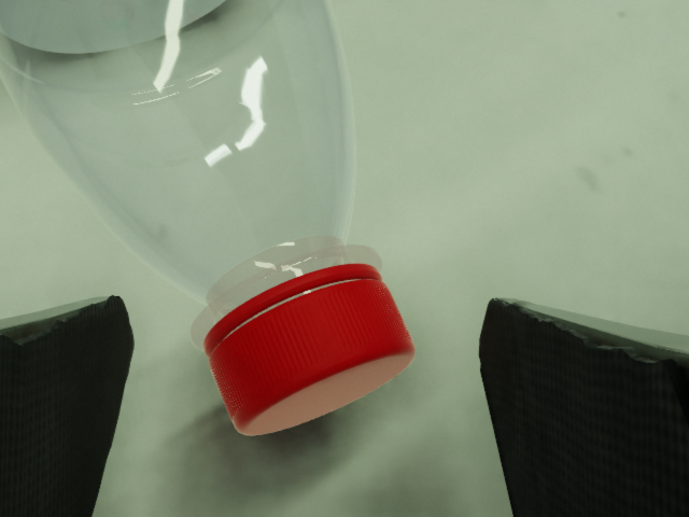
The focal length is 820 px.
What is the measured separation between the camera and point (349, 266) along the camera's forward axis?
12.7 cm

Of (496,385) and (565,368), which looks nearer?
(565,368)

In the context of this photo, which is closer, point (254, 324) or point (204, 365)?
point (254, 324)

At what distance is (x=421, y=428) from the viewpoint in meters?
0.164

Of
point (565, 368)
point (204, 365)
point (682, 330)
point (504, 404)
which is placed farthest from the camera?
point (682, 330)

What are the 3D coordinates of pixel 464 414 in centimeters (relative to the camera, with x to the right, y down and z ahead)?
(2.4, 3.2, 16.7)

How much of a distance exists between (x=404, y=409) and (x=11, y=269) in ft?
0.273

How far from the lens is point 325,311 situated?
0.121 m

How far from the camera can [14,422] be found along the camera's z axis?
0.268ft

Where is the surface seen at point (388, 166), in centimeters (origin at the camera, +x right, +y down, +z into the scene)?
(1.0, -2.1, 19.0)

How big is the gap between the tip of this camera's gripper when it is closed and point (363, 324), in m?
0.010

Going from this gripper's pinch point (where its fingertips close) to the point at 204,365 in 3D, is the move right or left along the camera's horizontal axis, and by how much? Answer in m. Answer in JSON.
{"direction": "left", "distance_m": 0.022}

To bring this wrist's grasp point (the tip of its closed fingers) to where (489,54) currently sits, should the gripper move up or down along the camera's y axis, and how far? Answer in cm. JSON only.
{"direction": "up", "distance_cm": 5.7}

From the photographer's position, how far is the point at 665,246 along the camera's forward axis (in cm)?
19.6

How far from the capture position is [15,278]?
160 mm

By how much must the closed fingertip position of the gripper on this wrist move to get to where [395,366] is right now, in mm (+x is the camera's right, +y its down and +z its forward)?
(14, 13, 12)

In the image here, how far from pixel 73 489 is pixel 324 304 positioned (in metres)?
0.043

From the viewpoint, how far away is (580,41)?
22.1cm

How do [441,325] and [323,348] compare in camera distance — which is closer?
[323,348]

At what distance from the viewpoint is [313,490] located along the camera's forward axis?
0.154 meters

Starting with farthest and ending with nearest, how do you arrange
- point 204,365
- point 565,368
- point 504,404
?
point 204,365, point 504,404, point 565,368

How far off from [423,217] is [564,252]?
0.034 metres

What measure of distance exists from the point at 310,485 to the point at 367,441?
14mm

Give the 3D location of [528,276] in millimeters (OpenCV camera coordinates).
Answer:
(41, 4, 185)

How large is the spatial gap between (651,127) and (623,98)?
0.010m

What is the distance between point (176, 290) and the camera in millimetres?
166

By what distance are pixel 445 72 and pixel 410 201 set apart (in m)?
0.040
